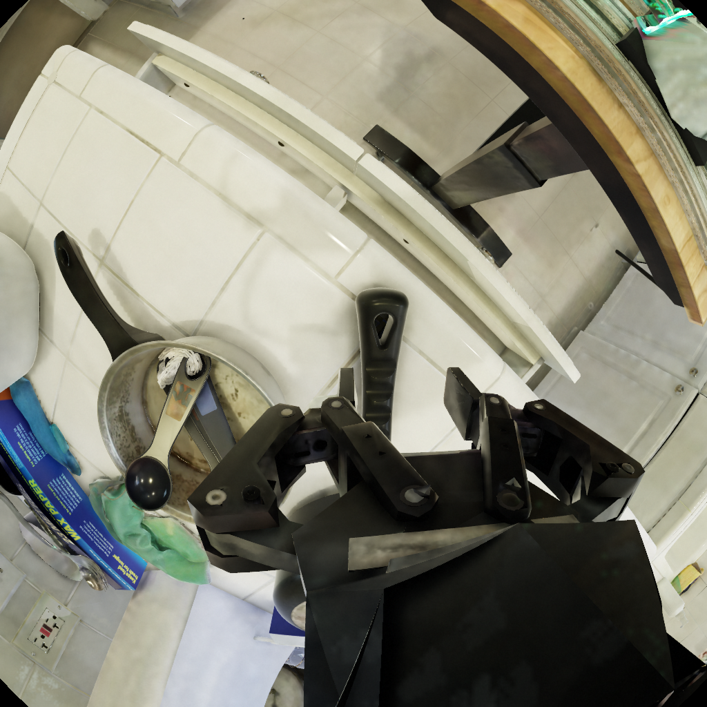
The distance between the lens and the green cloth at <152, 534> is 31.0 cm.
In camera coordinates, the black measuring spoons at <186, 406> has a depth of 22.5 cm.
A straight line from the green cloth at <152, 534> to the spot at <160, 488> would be 15.9 cm long.
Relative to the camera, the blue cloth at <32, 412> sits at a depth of 24.8 cm.
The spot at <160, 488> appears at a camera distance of 22.9 cm.
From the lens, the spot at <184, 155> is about 19.6 cm away.
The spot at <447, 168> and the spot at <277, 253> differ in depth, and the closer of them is the spot at <277, 253>.
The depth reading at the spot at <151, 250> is 21.8 cm.
